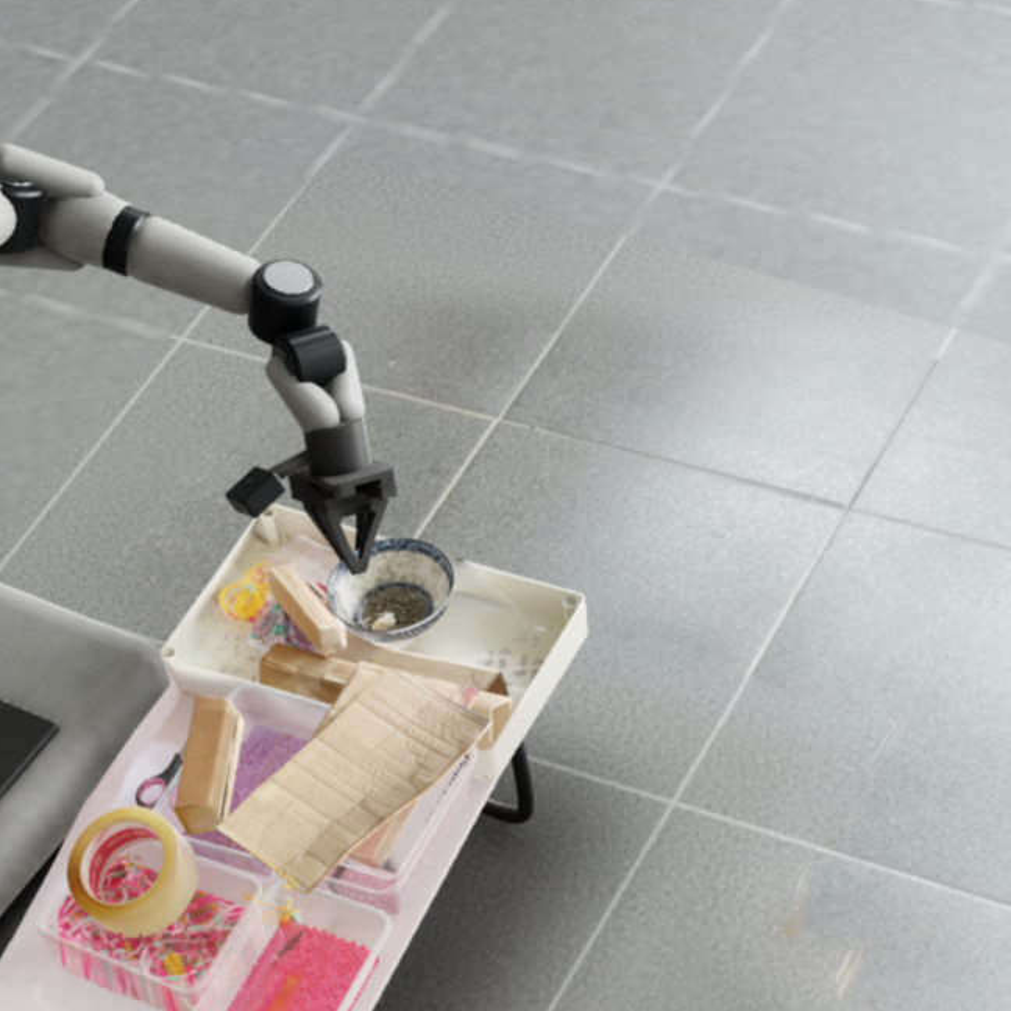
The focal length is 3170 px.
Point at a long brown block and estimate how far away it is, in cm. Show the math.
Position in the image: (200, 782)
Edges: (182, 761), (235, 770)
Apparent size = sqrt((235 - 182)**2 + (770 - 761)**2) = 54 px
Physical size ~ 4.8 cm
Depth = focal length * physical size / apparent size = 3170 * 4.8 / 54 = 281.8 cm
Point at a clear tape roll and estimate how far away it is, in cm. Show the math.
Position in the image: (94, 840)
Edges: (87, 826), (177, 917)
Apparent size = sqrt((177 - 87)**2 + (917 - 826)**2) = 128 px
Physical size ~ 11.1 cm
Depth = focal length * physical size / apparent size = 3170 * 11.1 / 128 = 274.9 cm
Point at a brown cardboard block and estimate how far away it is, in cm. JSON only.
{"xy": [319, 620], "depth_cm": 284.3}
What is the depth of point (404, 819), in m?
2.636
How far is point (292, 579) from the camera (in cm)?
290.3
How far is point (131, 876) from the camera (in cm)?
275.4
